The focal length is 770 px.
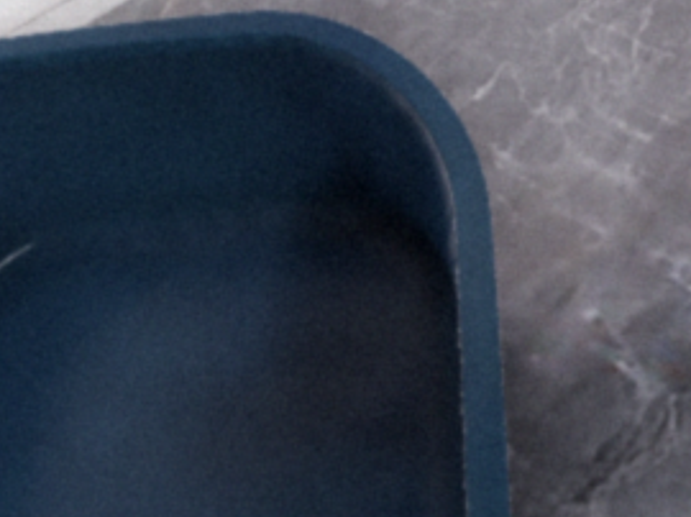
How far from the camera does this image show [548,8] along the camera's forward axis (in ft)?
0.689

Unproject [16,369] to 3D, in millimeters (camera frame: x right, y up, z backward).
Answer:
(-80, -26, -211)

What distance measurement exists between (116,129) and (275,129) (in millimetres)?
36

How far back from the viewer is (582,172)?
0.621 feet

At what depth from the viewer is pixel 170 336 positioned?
7.94 inches

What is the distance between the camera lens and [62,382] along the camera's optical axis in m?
0.206

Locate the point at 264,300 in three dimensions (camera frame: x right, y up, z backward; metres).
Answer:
(-0.019, -0.009, -0.198)

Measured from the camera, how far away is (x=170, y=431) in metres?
0.193

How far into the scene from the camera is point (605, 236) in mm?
182

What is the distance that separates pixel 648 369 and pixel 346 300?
7.1 centimetres

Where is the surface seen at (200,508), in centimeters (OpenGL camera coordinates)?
(-3.0, -5.2, -18.4)

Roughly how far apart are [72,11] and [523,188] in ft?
0.616

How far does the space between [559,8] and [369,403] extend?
0.395ft

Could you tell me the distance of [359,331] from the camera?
0.188 meters

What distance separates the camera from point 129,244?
0.215 m

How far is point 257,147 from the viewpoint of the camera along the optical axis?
182 mm
